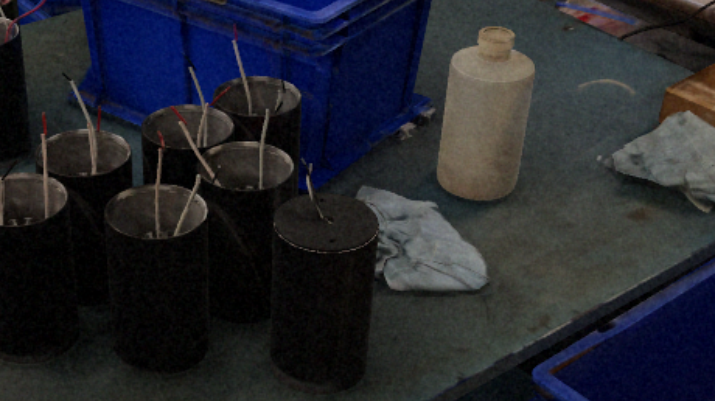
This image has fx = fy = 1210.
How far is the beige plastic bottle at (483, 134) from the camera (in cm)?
143.6
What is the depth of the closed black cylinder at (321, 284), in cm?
113.8
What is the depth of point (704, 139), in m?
1.461
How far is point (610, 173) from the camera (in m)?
1.496
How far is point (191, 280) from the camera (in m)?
1.121
